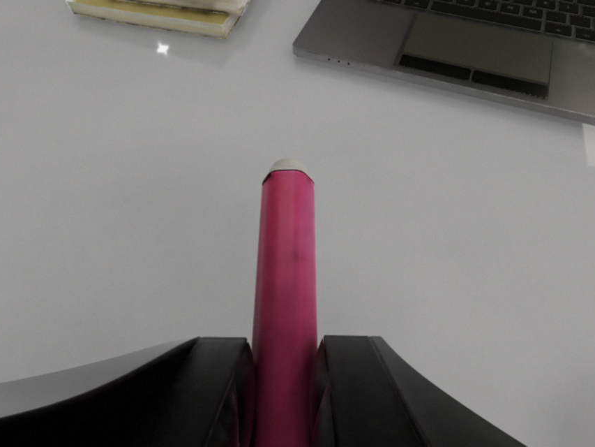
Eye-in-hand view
Q1. Compare the depth of the surface at (x=358, y=352) and the surface at (x=413, y=73); which is closer to the camera?
A1. surface at (x=358, y=352)

Q2. depth of the book seen at (x=220, y=24)
Measure in millimeters. Number only.
A2. 316

Q3. Please compare the surface at (x=336, y=339) and the surface at (x=20, y=396) and say which is nearer to the camera.
A3. surface at (x=20, y=396)

